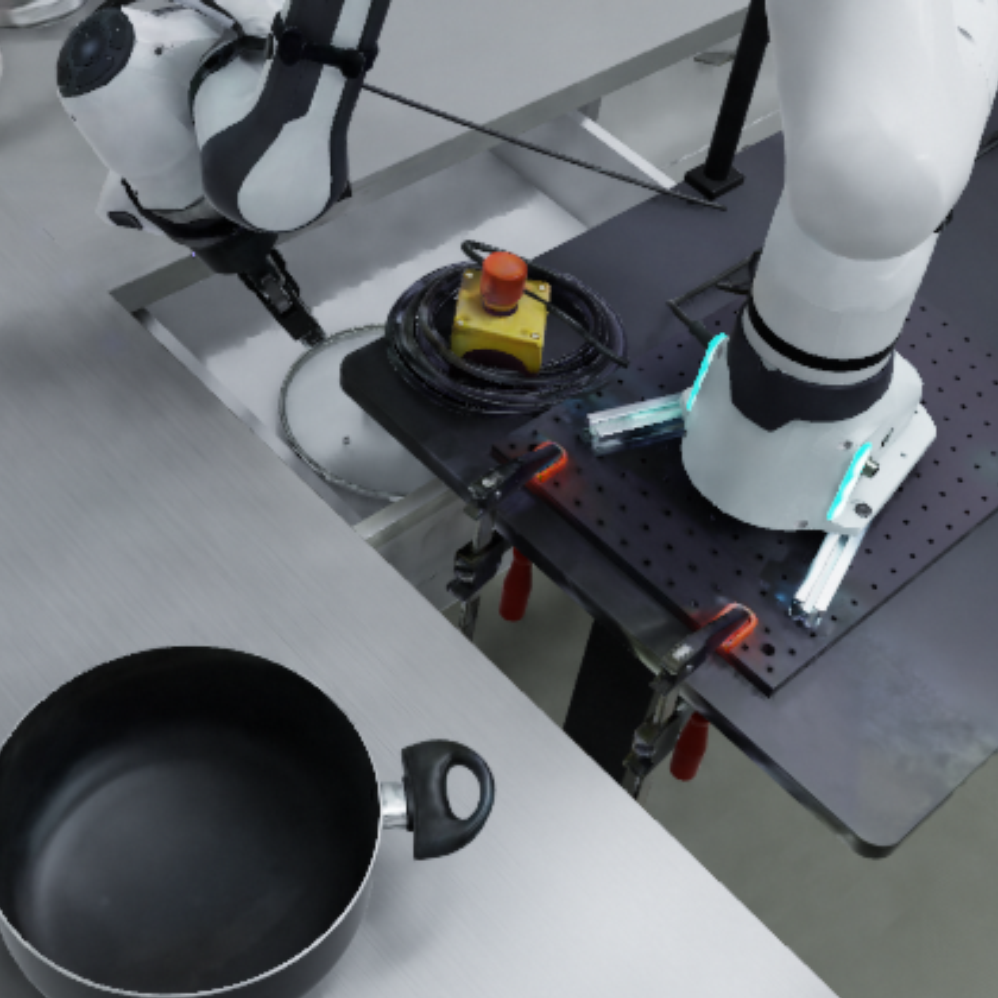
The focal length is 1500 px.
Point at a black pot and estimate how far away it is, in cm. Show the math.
Location: (174, 811)
Edges: (45, 997), (274, 661)
Apparent size = sqrt((274 - 45)^2 + (997 - 661)^2) = 407 px
Real size: about 25.4 cm
Depth = focal length * real size / apparent size = 1500 * 25.4 / 407 = 93.6 cm
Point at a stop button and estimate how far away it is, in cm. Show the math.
Location: (490, 295)
Edges: (493, 367), (509, 254)
Apparent size = sqrt((509 - 493)^2 + (367 - 254)^2) = 114 px
Real size: about 9.2 cm
Depth = focal length * real size / apparent size = 1500 * 9.2 / 114 = 121.1 cm
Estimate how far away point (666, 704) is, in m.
1.102
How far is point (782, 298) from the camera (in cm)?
102.5
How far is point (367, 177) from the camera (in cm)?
148.3
